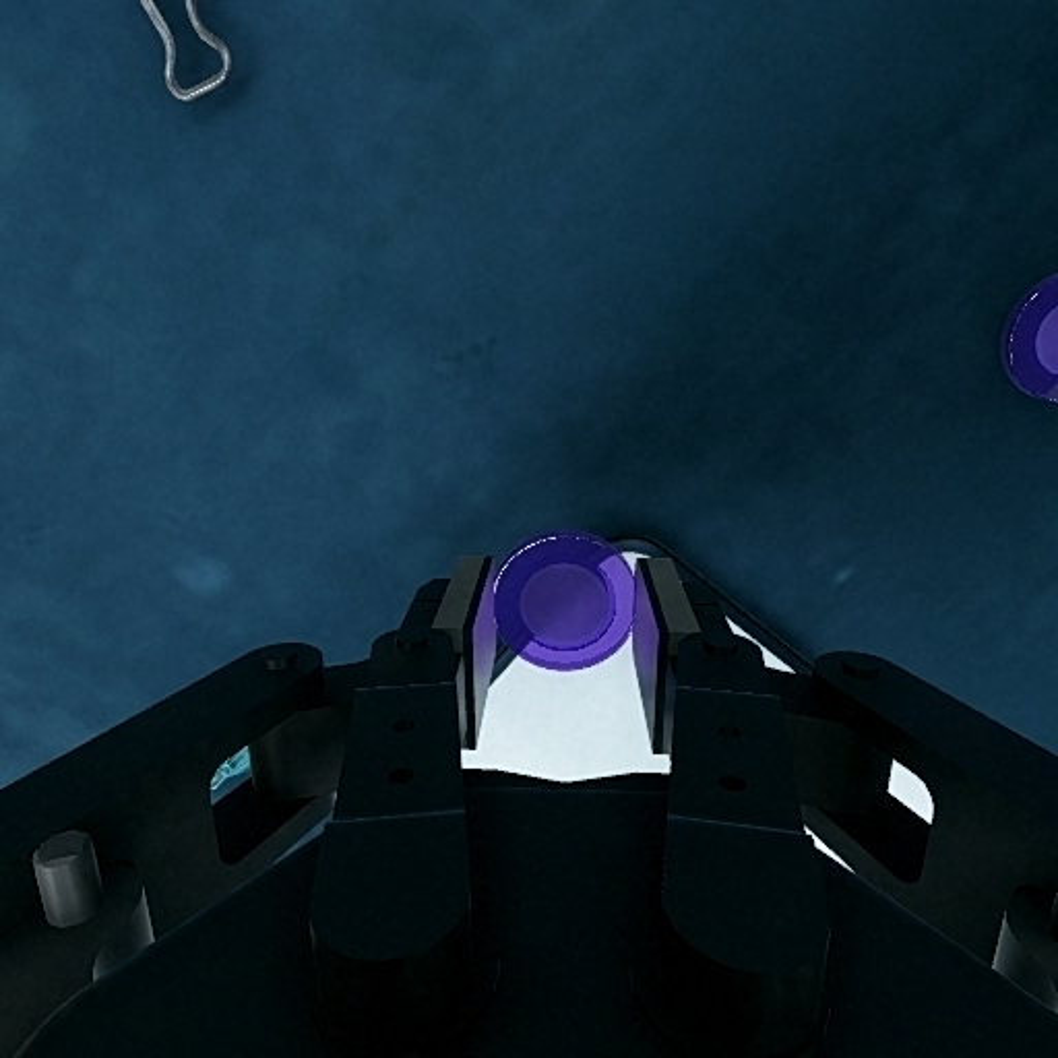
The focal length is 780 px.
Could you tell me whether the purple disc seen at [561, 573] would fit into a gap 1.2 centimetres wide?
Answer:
No.
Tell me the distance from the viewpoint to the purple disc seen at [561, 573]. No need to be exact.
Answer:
15 centimetres.
